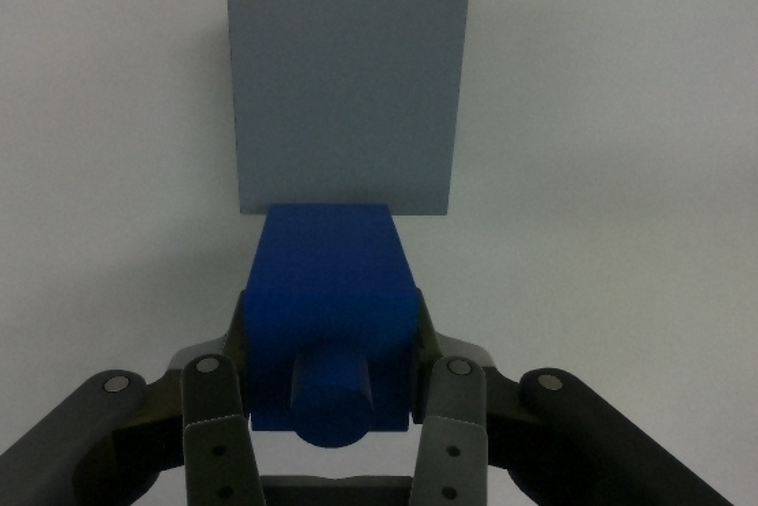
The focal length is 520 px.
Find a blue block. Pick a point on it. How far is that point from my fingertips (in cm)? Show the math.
Where the fingertips would meet: at (329, 313), depth ≈ 16.6 cm
Blue block: at (307, 258), depth ≈ 15.0 cm
Forward = object depth - fingertip depth = 15.0 - 16.6 = -1.6 cm
Right of the fingertips ≈ -0.7 cm
Down from the fingertips ≈ -1.8 cm
Distance = √(forward² + right² + down²) = √((-1.6)² + (-0.7)² + (-1.8)²) = 2.5 cm
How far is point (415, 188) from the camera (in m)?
0.22
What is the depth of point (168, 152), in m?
0.30
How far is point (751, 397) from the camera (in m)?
0.36
